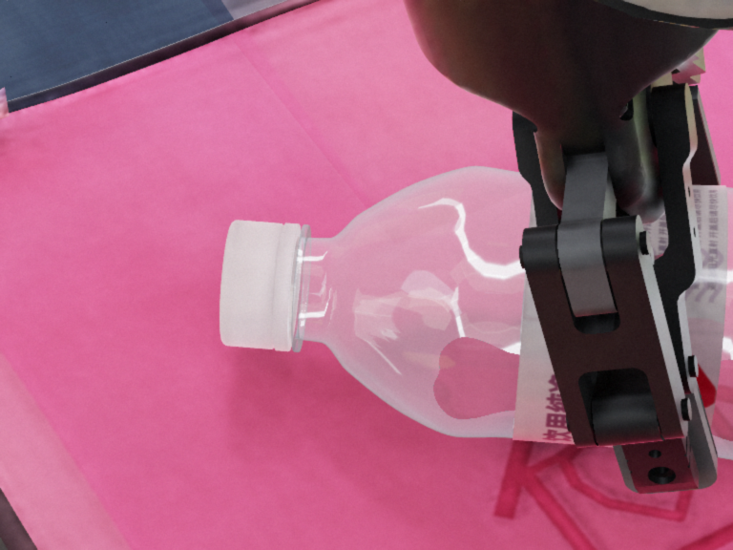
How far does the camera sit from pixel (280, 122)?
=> 77.4 centimetres.
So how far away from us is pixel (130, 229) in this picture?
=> 74.6 centimetres.
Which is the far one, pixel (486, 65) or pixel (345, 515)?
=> Pixel (345, 515).
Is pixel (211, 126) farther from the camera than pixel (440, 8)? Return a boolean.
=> True
